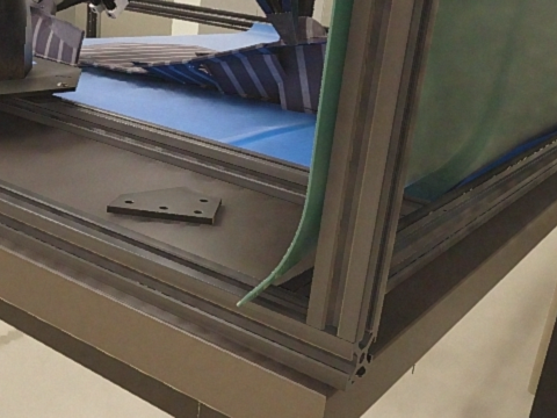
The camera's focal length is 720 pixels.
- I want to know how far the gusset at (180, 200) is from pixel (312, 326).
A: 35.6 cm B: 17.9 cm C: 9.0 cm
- B: 17.9 cm
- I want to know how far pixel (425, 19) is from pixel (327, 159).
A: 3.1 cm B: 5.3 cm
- B: 5.3 cm
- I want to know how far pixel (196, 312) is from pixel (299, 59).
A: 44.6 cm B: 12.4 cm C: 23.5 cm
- A: 44.6 cm
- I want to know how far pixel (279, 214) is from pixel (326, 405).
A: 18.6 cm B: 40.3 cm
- A: 18.6 cm
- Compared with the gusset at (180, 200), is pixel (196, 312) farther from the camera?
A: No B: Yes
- A: No
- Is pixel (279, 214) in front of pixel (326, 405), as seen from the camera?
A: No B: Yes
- A: No
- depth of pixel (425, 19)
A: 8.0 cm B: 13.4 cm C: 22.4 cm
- C: 22.4 cm
